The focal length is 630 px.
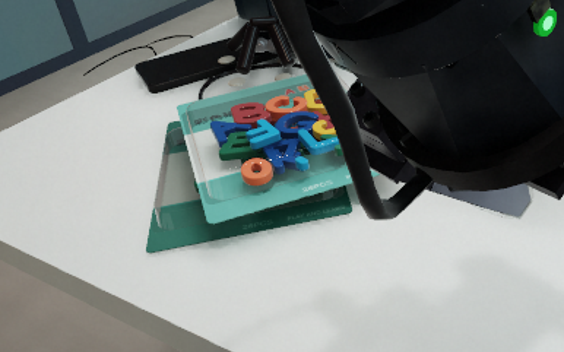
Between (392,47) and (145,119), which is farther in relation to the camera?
(145,119)

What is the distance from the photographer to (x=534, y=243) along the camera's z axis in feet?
1.163

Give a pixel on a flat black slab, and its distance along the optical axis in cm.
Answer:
(177,63), 67.8 cm

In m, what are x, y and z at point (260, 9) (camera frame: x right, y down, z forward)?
(-0.021, -0.192, 0.743)

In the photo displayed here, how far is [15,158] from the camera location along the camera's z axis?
57.3 centimetres

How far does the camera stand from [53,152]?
0.570 metres

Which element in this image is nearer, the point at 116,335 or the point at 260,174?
the point at 260,174

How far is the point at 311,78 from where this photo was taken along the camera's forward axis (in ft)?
0.359

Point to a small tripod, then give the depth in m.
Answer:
[259,44], 0.642 m

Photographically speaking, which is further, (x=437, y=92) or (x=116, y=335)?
(x=116, y=335)

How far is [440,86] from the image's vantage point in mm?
125

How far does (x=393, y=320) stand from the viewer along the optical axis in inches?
12.85

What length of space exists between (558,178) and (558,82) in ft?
0.097

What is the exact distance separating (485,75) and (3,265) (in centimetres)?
184.9

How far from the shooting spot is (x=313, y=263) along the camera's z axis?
37.9cm

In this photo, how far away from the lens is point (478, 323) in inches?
12.29

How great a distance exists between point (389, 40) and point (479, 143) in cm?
4.4

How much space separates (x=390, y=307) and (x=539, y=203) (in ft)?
0.422

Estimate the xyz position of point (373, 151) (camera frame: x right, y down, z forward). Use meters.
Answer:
(0.032, -0.009, 0.216)
